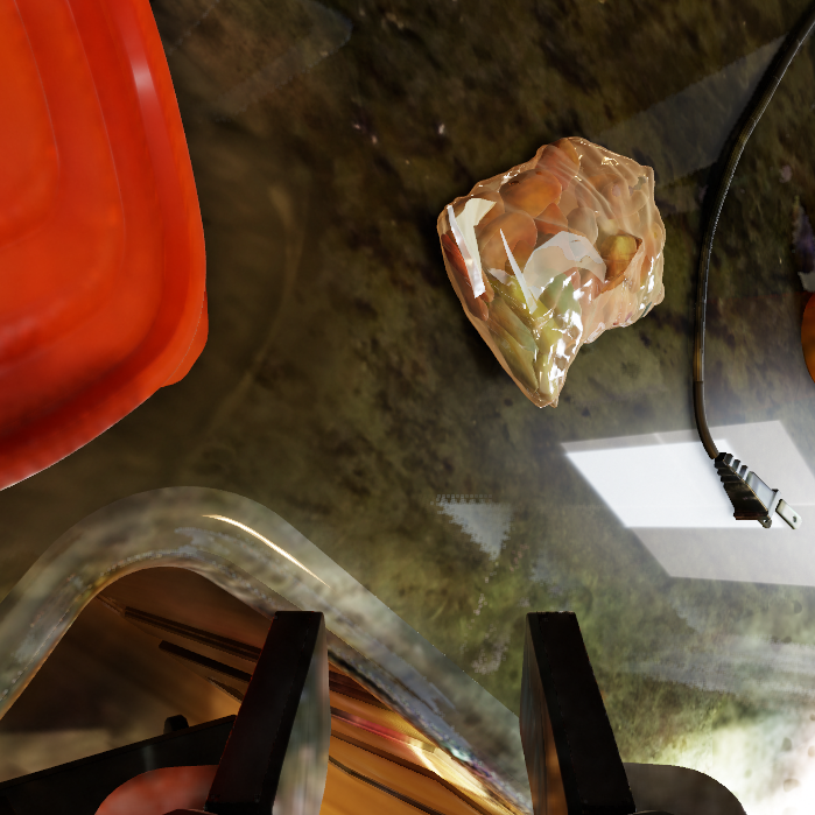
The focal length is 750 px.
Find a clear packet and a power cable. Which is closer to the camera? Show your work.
Clear packet: at (529, 275), depth ≈ 23.8 cm
Power cable: at (749, 501), depth ≈ 35.5 cm
Compare the depths: 23.8 < 35.5
Closer to the camera: clear packet
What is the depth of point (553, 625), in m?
0.101
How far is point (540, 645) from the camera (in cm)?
9.7
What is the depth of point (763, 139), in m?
0.392
